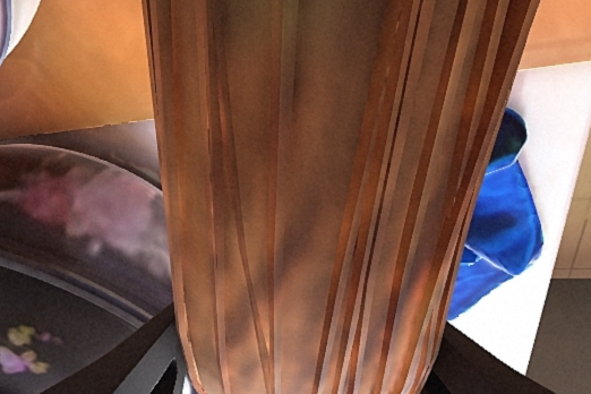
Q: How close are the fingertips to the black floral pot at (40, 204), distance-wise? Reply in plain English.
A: From the end effector fingertips to the black floral pot at (40, 204) it is 19.2 cm.
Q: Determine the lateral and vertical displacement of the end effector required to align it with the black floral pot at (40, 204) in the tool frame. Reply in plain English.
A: Aligning the claw with the black floral pot at (40, 204) in the gripper's own frame takes 14.3 cm left and 3.3 cm down.
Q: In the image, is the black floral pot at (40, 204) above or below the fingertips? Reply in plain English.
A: In the image, the black floral pot at (40, 204) is above the fingertips.
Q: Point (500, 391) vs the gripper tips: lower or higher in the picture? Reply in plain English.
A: Point (500, 391) is lower in the picture.
